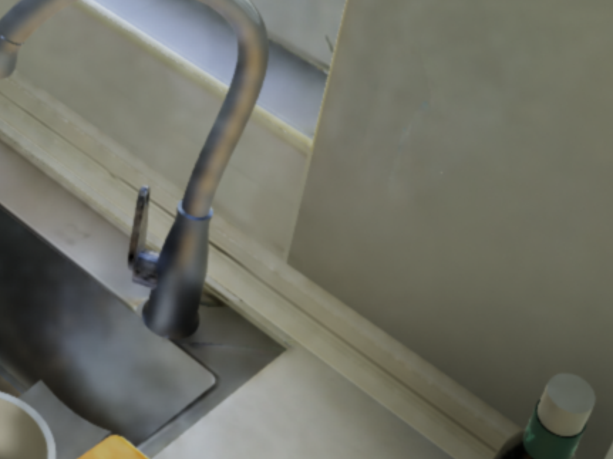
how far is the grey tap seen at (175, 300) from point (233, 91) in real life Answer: 22.2 cm
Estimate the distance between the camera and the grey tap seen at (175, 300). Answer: 119.5 cm
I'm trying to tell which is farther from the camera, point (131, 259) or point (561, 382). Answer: Point (131, 259)
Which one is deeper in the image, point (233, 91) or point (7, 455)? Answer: Point (7, 455)
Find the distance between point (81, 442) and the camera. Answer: 131.9 cm
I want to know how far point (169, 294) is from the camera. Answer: 119.2 cm
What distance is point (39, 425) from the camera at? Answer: 124.1 cm
